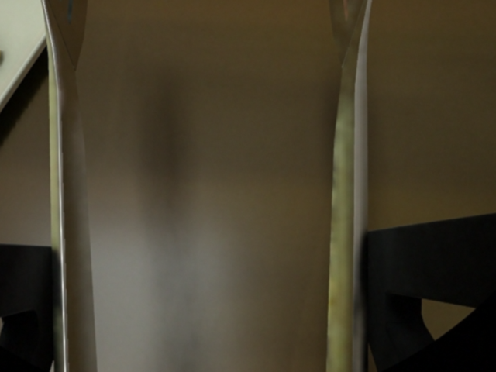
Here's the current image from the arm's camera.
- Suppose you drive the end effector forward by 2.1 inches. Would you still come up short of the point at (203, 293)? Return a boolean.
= true
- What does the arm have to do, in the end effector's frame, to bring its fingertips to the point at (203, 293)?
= left: 0.1 inches / down: 1.5 inches / forward: 2.8 inches
